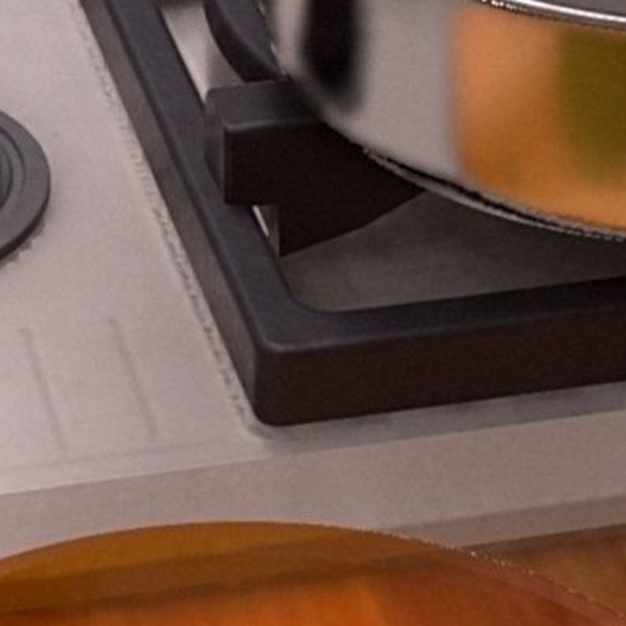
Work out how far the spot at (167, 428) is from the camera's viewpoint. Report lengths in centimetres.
32.1 centimeters.
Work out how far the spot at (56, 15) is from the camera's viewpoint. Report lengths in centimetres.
40.3 centimeters.
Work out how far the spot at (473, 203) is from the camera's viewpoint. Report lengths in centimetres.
31.4 centimeters.
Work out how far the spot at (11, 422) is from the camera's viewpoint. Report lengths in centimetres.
32.1 centimeters.
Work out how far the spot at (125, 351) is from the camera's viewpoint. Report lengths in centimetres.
33.4 centimeters.
